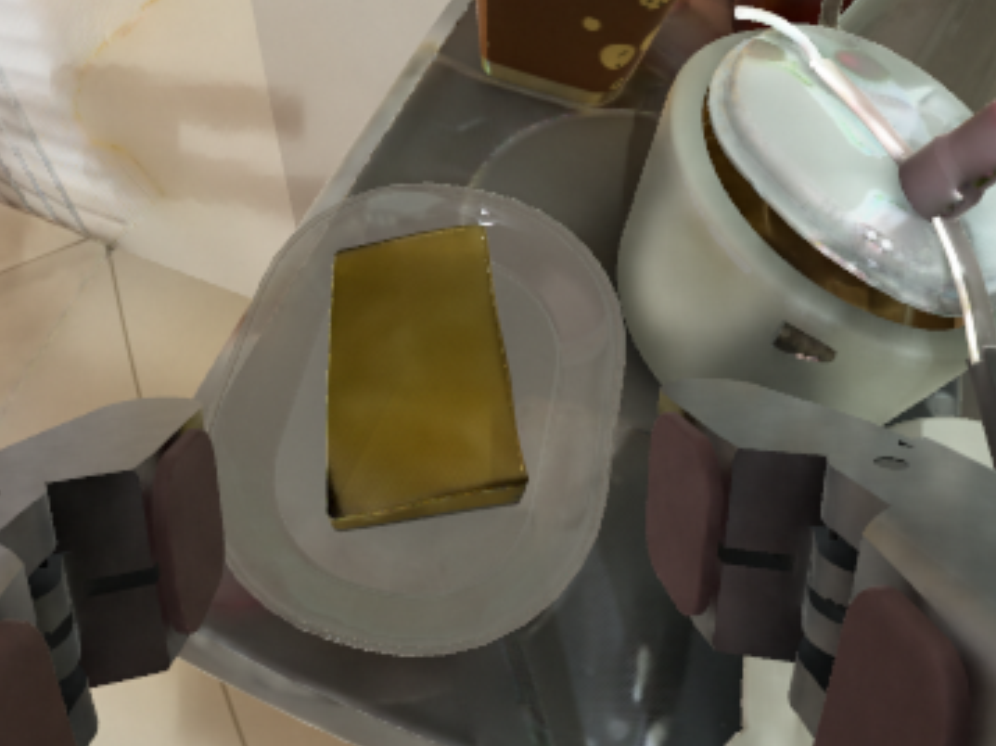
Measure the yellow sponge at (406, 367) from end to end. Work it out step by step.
Actual size ≈ 12.0 cm
Endpoints: (386, 239), (430, 517)
Size in pixels = √((430 − 386)² + (517 − 239)²) = 281 px
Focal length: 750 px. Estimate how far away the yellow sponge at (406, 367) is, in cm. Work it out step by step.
Depth = focal length × actual size ÷ size in pixels = 750 × 12.0 ÷ 281 = 32.0 cm
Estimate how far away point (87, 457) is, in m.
0.10
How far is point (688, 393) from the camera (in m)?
0.13
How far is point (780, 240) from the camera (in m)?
0.30
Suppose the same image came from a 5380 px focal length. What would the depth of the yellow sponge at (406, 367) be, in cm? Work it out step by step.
Depth = focal length × actual size ÷ size in pixels = 5380 × 12.0 ÷ 281 = 229.8 cm
